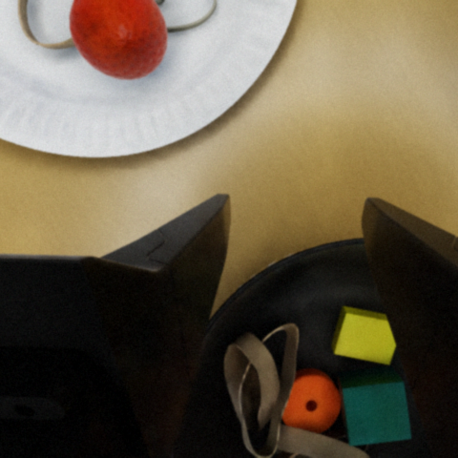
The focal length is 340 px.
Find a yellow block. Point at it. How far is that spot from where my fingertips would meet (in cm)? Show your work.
Where the fingertips would meet: at (296, 210), depth: about 11.3 cm
Yellow block: at (371, 335), depth: about 18.9 cm
Ahead = object depth - fingertip depth = 18.9 - 11.3 = 7.6 cm
Right of the fingertips: about 4.8 cm
Down from the fingertips: about 6.6 cm
Distance = sqrt(ahead^2 + right^2 + down^2) = sqrt(7.6^2 + 4.8^2 + 6.6^2) = 11.2 cm
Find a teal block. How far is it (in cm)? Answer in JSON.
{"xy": [387, 415], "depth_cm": 18.0}
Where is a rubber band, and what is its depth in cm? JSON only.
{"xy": [64, 45], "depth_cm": 17.5}
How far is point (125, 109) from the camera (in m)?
0.182
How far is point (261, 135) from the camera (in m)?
0.195
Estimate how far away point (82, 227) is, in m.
0.194
